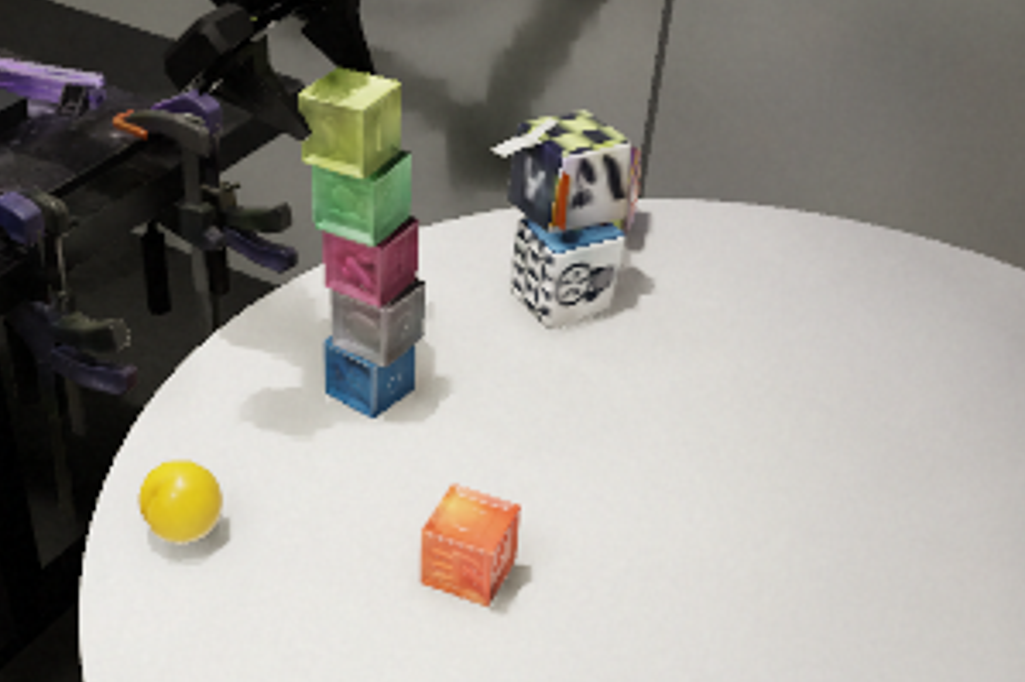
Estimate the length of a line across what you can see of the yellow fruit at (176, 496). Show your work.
Physical span ≈ 5.9 cm
Edges: (151, 471), (210, 530)
Span in the image = √((210 - 151)² + (530 - 471)²) = 83 px
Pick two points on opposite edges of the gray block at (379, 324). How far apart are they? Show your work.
Physical span ≈ 7.3 cm
Edges: (333, 330), (424, 319)
Span in the image = √((424 - 333)² + (330 - 319)²) = 92 px
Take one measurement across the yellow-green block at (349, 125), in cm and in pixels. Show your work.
Physical span ≈ 7.6 cm
Edges: (349, 72), (349, 174)
Span in the image = 174 - 72 = 102 px
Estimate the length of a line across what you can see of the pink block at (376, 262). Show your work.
Physical span ≈ 7.4 cm
Edges: (322, 262), (417, 262)
Span in the image = 417 - 322 = 95 px
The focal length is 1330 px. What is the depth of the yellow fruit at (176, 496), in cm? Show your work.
Depth = focal length × physical span / span in the image = 1330 × 5.9 / 83 = 94.5 cm
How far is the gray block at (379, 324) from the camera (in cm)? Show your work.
Depth = focal length × physical span / span in the image = 1330 × 7.3 / 92 = 105.5 cm
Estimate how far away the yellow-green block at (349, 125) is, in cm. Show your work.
Depth = focal length × physical span / span in the image = 1330 × 7.6 / 102 = 99.1 cm
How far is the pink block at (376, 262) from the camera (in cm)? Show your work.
Depth = focal length × physical span / span in the image = 1330 × 7.4 / 95 = 103.6 cm
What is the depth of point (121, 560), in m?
0.944
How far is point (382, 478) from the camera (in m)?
1.018
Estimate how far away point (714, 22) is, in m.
1.792
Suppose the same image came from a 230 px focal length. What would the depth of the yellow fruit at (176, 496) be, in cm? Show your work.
Depth = focal length × physical span / span in the image = 230 × 5.9 / 83 = 16.3 cm
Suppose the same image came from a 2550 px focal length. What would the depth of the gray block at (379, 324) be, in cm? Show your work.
Depth = focal length × physical span / span in the image = 2550 × 7.3 / 92 = 202.3 cm
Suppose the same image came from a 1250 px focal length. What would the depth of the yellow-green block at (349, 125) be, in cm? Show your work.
Depth = focal length × physical span / span in the image = 1250 × 7.6 / 102 = 93.1 cm
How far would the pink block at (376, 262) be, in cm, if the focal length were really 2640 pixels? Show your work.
Depth = focal length × physical span / span in the image = 2640 × 7.4 / 95 = 205.6 cm
